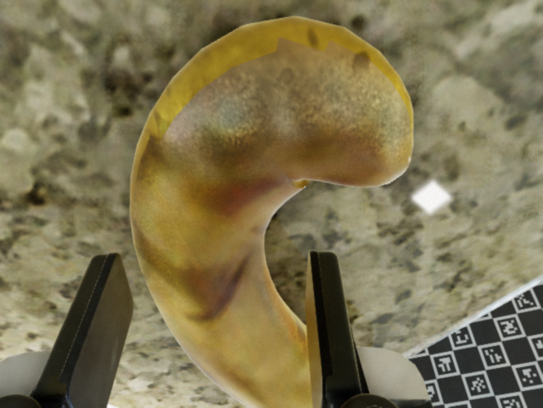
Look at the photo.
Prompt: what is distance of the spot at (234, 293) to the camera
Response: 11.5 centimetres.

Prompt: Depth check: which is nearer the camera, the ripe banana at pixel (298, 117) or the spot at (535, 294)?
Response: The ripe banana at pixel (298, 117).

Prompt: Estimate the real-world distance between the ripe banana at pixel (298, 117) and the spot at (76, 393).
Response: 6.5 centimetres.

